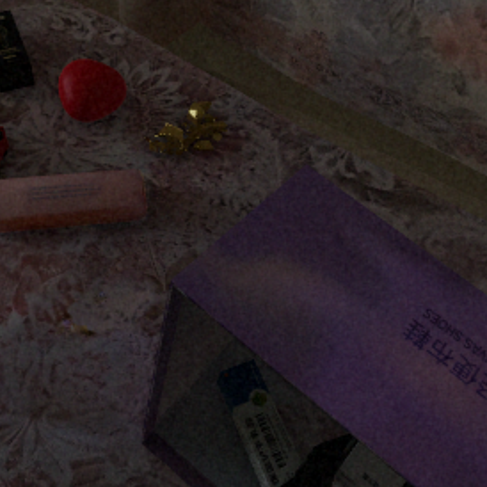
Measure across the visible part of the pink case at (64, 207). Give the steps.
Physical size ≈ 5.1 cm
Edges: (61, 174), (66, 227)
Size in the image = √((66 - 61)² + (227 - 174)²) = 53 px
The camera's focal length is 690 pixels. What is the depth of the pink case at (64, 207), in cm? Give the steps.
Depth = focal length · physical size / size in the image = 690 · 5.1 / 53 = 66.4 cm
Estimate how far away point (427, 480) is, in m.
0.331
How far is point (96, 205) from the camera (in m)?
0.650
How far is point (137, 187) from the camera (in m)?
0.663
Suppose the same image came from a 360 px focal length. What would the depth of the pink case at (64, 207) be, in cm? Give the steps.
Depth = focal length · physical size / size in the image = 360 · 5.1 / 53 = 34.6 cm
